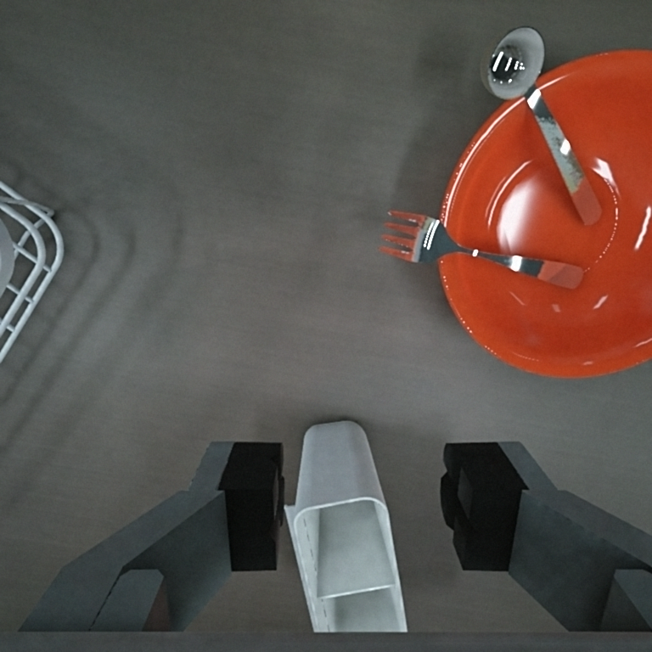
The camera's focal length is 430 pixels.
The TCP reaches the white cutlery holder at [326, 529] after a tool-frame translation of 0.3 inches to the left, 7.3 inches down and 7.1 inches forward.
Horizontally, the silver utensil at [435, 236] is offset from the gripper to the right.
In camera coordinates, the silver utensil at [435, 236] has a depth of 9.2 inches.
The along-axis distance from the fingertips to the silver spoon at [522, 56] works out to 6.5 inches.
